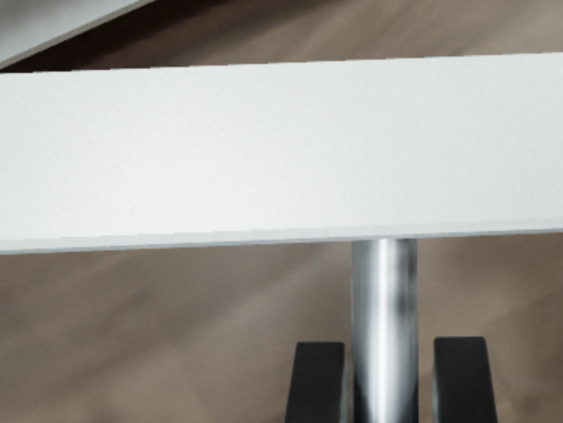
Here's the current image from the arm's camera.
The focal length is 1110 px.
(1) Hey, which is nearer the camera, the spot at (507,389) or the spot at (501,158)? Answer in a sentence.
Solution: The spot at (507,389) and the spot at (501,158) differ in depth, and the closer of them is the spot at (501,158).
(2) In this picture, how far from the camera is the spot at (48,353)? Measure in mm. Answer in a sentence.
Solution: The distance from the camera to the spot at (48,353) is 847 mm.
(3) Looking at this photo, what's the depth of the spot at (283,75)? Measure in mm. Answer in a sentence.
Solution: The distance from the camera to the spot at (283,75) is 118 mm.
